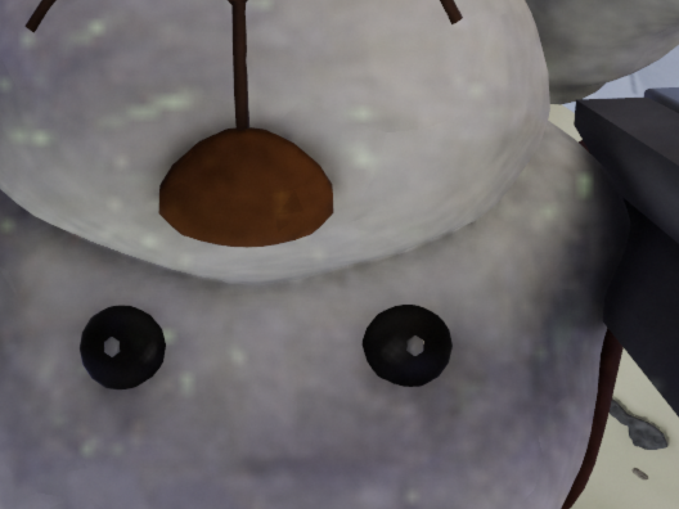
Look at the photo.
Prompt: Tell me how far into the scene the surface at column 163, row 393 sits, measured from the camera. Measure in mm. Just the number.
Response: 86

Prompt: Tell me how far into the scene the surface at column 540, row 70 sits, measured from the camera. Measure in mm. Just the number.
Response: 73

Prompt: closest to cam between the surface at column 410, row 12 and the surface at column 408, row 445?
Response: surface at column 410, row 12

